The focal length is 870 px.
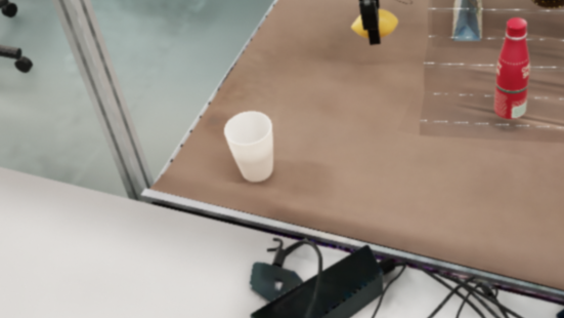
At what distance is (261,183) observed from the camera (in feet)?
4.970

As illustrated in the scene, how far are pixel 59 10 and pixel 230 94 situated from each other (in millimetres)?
471

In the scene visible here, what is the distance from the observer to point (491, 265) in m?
1.323

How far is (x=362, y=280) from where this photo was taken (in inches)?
50.26

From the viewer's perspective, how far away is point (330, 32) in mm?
1781

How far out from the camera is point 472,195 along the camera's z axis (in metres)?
1.434

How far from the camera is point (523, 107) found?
1.484 metres

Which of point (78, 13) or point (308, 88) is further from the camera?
point (308, 88)

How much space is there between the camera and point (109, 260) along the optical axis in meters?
1.437

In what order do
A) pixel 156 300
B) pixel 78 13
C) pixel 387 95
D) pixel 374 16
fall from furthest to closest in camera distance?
1. pixel 387 95
2. pixel 374 16
3. pixel 156 300
4. pixel 78 13

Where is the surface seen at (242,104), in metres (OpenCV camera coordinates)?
(-0.076, -0.105, 1.664)

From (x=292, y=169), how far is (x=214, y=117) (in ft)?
0.699

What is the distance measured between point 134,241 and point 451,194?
535 mm

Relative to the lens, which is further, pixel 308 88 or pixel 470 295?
pixel 308 88

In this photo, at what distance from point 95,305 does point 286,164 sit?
40.8 cm

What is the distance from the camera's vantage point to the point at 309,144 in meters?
1.566

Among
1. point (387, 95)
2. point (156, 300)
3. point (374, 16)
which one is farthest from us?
point (387, 95)

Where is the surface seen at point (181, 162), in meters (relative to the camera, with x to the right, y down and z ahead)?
(-0.182, 0.006, 1.576)

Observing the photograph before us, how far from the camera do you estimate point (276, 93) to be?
65.81 inches

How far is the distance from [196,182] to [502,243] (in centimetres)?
53.3

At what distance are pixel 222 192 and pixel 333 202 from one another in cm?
19.5

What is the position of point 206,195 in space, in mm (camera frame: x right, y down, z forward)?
(-131, 63, 1501)

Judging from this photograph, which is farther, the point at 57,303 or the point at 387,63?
the point at 387,63
